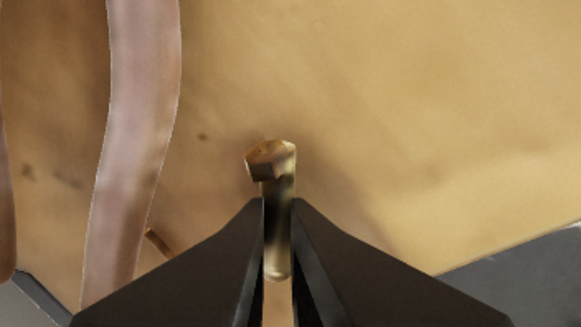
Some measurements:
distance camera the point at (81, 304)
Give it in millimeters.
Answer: 139
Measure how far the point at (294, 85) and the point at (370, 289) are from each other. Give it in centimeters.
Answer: 7.5
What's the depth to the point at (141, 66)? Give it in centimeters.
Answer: 10.6
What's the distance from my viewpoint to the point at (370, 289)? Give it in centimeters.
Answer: 6.6
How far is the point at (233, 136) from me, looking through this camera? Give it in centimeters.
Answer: 14.1
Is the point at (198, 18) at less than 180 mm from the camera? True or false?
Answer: true
